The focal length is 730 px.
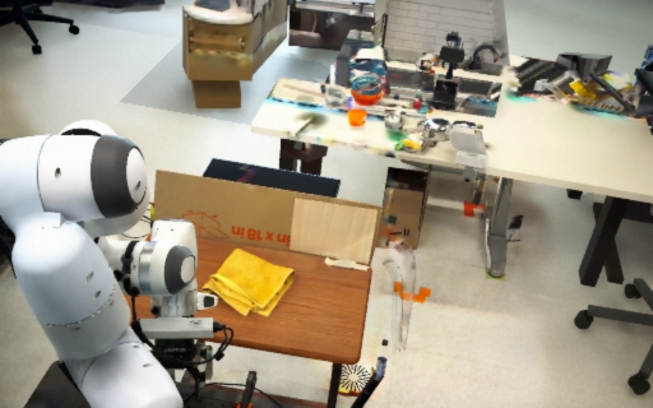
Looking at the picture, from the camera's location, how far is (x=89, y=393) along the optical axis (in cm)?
102.9

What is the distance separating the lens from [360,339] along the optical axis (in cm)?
167.1

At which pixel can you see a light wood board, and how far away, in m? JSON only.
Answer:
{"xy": [318, 228], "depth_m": 1.895}

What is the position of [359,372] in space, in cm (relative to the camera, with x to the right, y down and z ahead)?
(11.5, 59.9, 257.7)

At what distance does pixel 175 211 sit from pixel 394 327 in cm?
102.3

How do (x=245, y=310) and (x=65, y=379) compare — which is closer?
(x=65, y=379)

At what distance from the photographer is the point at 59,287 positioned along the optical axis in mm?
867

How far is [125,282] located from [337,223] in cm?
74.4

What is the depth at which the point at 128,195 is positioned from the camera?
0.88 m

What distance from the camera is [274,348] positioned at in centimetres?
163.4

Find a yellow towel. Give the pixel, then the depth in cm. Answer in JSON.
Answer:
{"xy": [255, 292], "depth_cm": 173.3}

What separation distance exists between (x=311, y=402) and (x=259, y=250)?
2.370 feet

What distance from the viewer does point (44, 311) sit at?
35.08 inches

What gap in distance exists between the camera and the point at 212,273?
5.962 ft

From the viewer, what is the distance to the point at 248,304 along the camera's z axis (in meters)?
1.72

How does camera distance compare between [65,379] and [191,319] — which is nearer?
[191,319]

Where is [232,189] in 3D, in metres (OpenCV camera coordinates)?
(-0.243, -0.038, 1.887)

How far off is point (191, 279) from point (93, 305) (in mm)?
395

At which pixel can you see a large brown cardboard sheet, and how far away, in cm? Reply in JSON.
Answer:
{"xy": [259, 213], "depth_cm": 190.3}
